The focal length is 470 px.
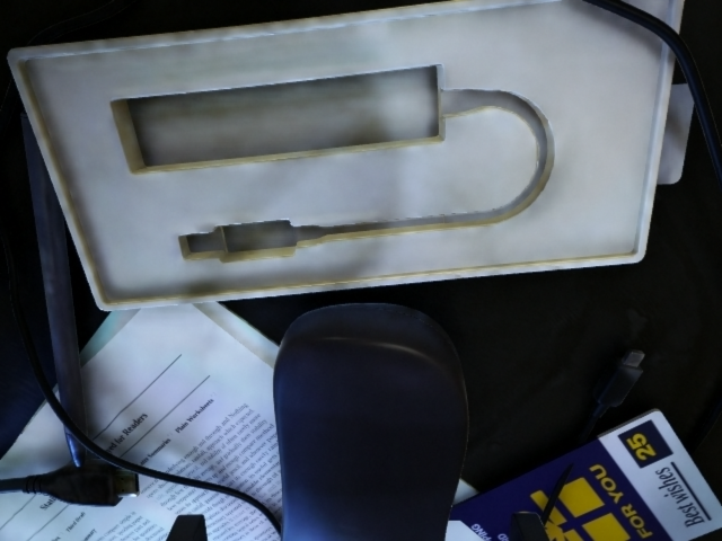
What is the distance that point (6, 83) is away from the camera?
166 millimetres

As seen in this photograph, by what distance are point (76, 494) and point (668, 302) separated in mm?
283

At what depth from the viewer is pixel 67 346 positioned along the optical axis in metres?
0.198

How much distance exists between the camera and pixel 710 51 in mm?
162

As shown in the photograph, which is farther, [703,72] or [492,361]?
[492,361]

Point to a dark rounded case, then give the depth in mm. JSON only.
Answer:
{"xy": [371, 398], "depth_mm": 170}

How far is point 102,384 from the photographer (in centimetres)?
21.4

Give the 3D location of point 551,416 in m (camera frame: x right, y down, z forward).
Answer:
(0.091, 0.070, 0.226)

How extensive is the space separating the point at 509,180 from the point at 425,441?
100 mm

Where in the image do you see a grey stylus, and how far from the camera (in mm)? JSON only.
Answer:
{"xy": [65, 339], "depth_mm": 196}

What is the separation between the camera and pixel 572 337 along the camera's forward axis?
20.8 centimetres

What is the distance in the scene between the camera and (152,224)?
0.556 feet

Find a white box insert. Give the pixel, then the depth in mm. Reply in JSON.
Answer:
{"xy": [327, 103], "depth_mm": 165}

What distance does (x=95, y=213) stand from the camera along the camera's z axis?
16.7cm

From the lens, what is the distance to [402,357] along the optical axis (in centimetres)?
16.4

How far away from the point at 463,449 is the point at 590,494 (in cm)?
10.6

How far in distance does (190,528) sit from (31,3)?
173mm

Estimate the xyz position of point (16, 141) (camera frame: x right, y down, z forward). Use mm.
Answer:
(-128, -48, 174)

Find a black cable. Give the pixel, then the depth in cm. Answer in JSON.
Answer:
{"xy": [41, 380], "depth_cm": 19.7}

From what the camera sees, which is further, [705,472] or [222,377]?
[705,472]

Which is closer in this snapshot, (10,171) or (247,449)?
(10,171)
